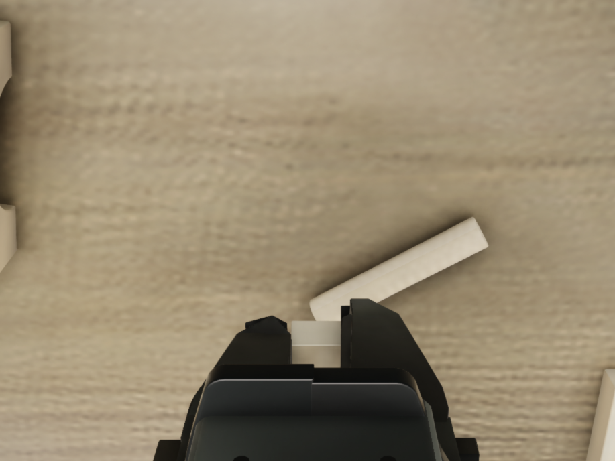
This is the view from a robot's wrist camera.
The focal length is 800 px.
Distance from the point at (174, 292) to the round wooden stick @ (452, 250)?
about 3.0 inches
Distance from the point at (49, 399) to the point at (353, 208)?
about 4.2 inches
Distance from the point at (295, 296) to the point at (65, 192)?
about 2.6 inches
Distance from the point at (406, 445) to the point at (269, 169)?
about 4.8 inches
